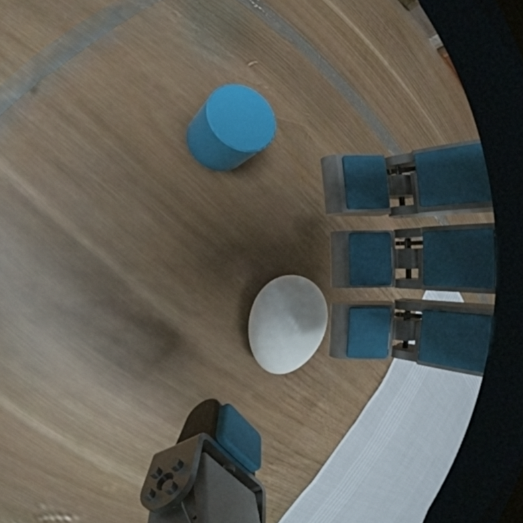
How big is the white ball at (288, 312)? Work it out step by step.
True size: about 5.6 cm
Opposite edges: (288, 275), (288, 372)
Size in pixels = 372 - 275 = 97 px
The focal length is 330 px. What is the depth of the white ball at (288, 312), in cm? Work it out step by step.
Depth = focal length * true size / size in pixels = 330 * 5.6 / 97 = 19.1 cm
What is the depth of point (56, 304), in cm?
17.0
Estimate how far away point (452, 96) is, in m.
0.337
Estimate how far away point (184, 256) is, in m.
0.197
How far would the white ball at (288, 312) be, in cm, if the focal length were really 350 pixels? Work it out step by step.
Depth = focal length * true size / size in pixels = 350 * 5.6 / 97 = 20.2 cm
